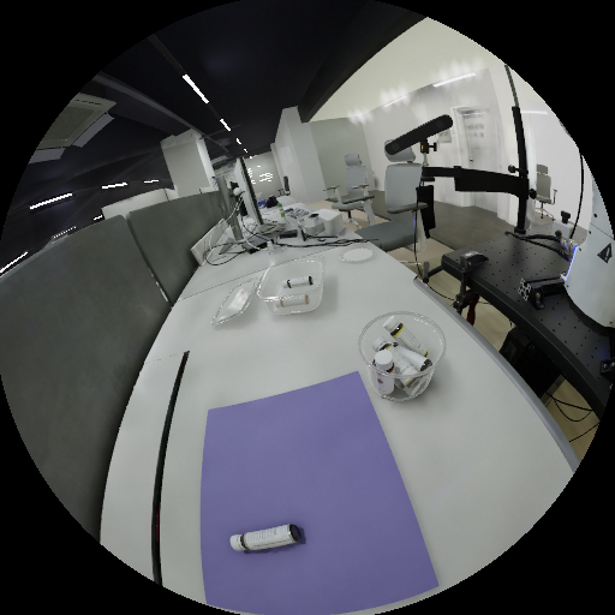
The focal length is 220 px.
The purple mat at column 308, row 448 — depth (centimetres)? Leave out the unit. 24
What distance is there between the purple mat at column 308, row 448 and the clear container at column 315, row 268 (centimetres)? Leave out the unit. 43
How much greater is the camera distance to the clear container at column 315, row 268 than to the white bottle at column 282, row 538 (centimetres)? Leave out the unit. 44
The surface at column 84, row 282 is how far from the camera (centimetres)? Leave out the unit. 33
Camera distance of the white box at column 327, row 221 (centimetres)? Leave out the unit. 83
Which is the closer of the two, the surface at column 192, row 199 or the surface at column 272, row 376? surface at column 272, row 376
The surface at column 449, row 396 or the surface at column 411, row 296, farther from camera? surface at column 411, row 296
